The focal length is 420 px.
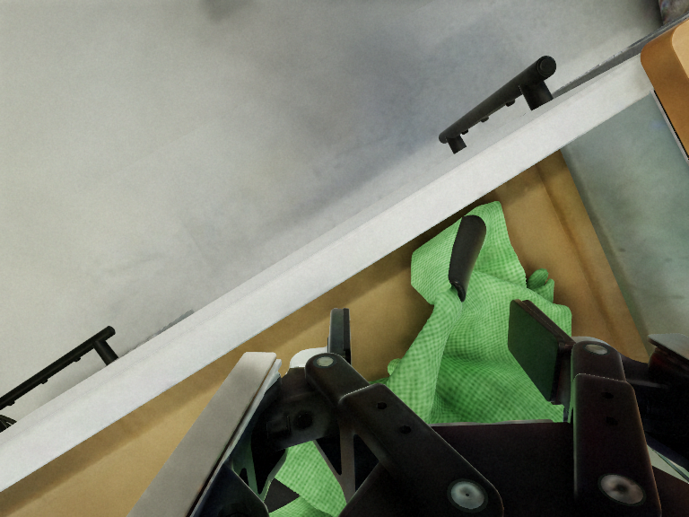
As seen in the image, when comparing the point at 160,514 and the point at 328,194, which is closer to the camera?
the point at 160,514

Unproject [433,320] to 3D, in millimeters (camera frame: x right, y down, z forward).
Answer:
(32, 22, 148)

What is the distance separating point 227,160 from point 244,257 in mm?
157

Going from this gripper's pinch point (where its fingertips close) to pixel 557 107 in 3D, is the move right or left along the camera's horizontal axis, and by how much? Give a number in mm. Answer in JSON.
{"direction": "right", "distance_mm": 34}

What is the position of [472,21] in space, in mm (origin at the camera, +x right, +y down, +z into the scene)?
(208, -386, 679)

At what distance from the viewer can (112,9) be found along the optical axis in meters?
0.640

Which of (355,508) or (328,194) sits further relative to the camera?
(328,194)

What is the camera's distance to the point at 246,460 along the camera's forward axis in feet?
0.308

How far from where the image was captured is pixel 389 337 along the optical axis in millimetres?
209

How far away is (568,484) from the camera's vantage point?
0.078m

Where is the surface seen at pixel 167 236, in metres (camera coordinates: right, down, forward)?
(-0.284, -0.035, 0.669)

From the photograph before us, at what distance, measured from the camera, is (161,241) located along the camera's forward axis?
0.669m

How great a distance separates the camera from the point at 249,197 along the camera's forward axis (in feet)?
2.211

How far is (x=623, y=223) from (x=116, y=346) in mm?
715

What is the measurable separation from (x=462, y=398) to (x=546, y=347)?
0.052 meters

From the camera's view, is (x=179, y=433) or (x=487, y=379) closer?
(x=487, y=379)

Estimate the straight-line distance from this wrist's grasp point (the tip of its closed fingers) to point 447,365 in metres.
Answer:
0.028

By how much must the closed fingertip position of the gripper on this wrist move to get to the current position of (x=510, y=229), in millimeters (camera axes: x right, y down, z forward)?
(49, -39, 36)

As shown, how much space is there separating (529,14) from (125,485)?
813 mm

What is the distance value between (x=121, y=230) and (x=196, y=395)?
0.557 m

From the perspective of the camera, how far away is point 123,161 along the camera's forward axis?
65.7 centimetres

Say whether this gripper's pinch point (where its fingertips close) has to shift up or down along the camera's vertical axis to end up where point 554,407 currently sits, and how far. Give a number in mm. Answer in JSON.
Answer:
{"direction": "down", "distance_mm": 38}

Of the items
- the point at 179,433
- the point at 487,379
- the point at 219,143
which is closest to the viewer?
the point at 487,379

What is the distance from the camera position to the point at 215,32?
0.653m

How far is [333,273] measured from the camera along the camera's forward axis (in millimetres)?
131

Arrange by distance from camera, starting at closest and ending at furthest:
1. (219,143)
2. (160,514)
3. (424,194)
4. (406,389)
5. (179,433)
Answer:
(160,514) < (424,194) < (406,389) < (179,433) < (219,143)

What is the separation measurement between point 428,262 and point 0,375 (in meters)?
0.784
